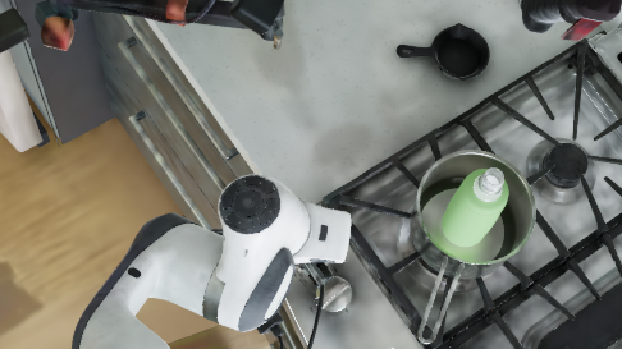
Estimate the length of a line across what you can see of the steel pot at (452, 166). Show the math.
Real span ≈ 14.8 cm
Opposite edges: (414, 204), (488, 274)
Span in pixels = √((488 − 414)² + (274 − 204)²) = 102 px
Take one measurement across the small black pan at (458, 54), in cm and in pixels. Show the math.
Real span ≈ 7.1 cm
Opposite edges: (438, 66), (454, 25)
Span in pixels = √((454 − 438)² + (66 − 25)²) = 44 px
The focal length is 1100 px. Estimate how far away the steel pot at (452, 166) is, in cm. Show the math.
Distance = focal length × real span / span in pixels = 1100 × 14.8 / 102 = 159.6 cm
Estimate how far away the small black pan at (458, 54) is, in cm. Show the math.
Distance = focal length × real span / span in pixels = 1100 × 7.1 / 44 = 177.5 cm
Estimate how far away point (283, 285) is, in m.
1.28
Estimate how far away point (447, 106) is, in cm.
174.8
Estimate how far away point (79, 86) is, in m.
2.35
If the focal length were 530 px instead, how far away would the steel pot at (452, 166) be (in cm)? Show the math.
Distance = focal length × real span / span in pixels = 530 × 14.8 / 102 = 76.9 cm
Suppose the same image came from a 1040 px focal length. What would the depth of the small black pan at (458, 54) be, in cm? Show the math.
Distance = focal length × real span / span in pixels = 1040 × 7.1 / 44 = 167.8 cm
